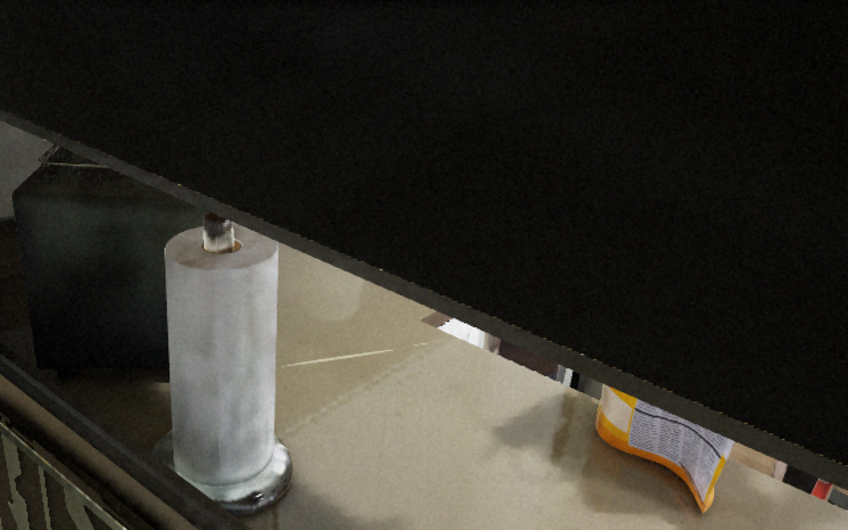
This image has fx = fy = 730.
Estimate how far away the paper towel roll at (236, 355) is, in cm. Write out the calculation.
Real span ~ 11.8 cm
Edges: (169, 355), (275, 355)
Span in the image = 275 - 169 = 106 px
Depth = focal length * real span / span in the image = 730 * 11.8 / 106 = 81.3 cm
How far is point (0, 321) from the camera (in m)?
1.206
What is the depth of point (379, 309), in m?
1.377
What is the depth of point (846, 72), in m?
0.293
